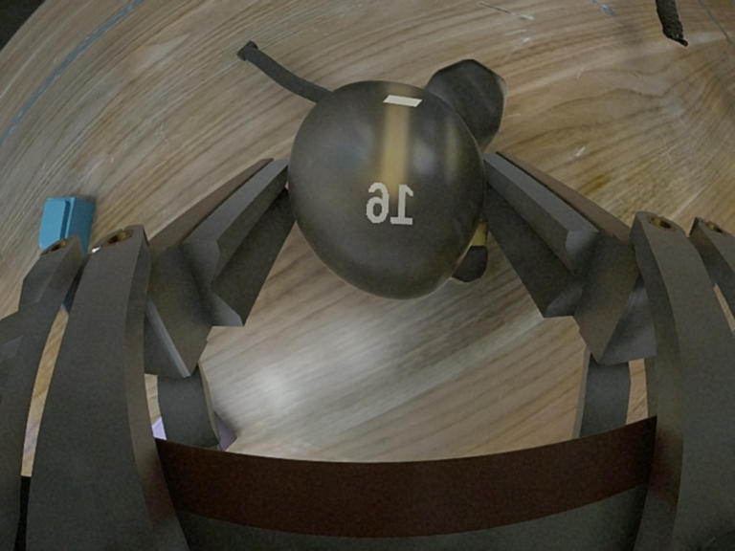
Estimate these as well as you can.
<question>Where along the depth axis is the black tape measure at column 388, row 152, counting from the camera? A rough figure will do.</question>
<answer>About 0.09 metres</answer>
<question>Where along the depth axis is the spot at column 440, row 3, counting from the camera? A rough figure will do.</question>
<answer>About 0.15 metres</answer>
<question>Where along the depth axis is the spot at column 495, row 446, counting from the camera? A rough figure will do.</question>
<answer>About 0.14 metres</answer>
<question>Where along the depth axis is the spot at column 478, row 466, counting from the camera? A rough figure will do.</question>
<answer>About 0.02 metres</answer>
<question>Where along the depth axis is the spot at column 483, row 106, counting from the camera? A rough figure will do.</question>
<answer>About 0.09 metres</answer>
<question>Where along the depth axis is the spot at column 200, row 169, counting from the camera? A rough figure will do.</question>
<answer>About 0.15 metres</answer>
